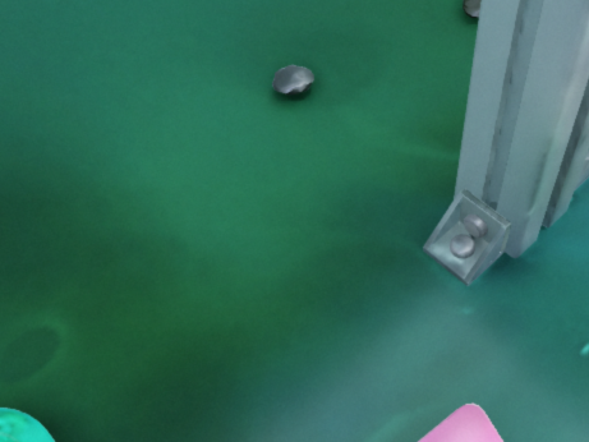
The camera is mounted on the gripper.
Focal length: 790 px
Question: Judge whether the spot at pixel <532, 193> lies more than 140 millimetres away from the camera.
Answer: yes

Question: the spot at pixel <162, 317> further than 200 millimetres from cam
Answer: yes

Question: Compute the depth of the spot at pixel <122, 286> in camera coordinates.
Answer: 396 millimetres, roughly.

